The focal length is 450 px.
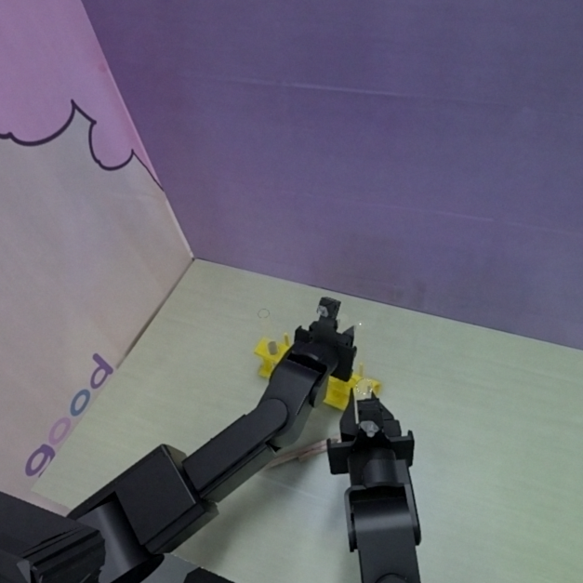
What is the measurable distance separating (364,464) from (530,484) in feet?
1.378

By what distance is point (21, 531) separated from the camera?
16.8 centimetres

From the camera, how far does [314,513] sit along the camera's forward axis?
29.22 inches

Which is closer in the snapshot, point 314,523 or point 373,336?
point 314,523

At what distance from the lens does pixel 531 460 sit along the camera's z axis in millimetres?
749

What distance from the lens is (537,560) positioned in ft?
2.153

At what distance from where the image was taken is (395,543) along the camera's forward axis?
430 millimetres

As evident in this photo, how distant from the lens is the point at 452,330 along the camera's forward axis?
93.6cm

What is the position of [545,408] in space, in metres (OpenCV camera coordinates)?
(0.474, 0.221, 0.803)

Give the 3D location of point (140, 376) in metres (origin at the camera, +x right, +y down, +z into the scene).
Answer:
(-0.317, 0.182, 0.961)

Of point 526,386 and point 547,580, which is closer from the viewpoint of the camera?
point 547,580

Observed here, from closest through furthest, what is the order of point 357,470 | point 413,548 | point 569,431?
point 413,548 → point 357,470 → point 569,431

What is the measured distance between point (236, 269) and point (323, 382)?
1.879ft

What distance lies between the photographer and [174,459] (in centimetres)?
57.4

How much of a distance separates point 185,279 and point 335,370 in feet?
1.843

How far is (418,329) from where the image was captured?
948 mm

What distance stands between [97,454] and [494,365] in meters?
0.790
